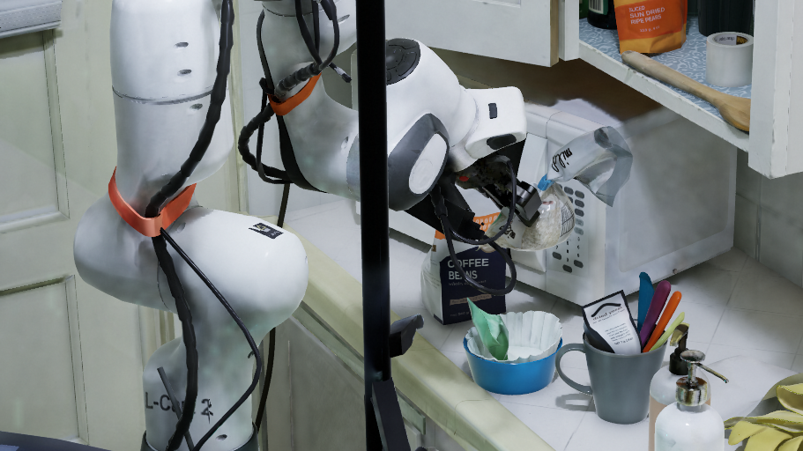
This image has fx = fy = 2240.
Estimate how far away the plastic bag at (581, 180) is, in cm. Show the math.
Actual span ≈ 18.3 cm
Opposite edges: (525, 250), (620, 134)
Span in pixels = sqrt((620 - 525)^2 + (250 - 134)^2) = 150 px
Distance from the camera = focal length * actual span / span in pixels = 2240 * 18.3 / 150 = 273.3 cm
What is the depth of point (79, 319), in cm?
327.0
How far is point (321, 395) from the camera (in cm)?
305.3
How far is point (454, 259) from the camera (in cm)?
241.4
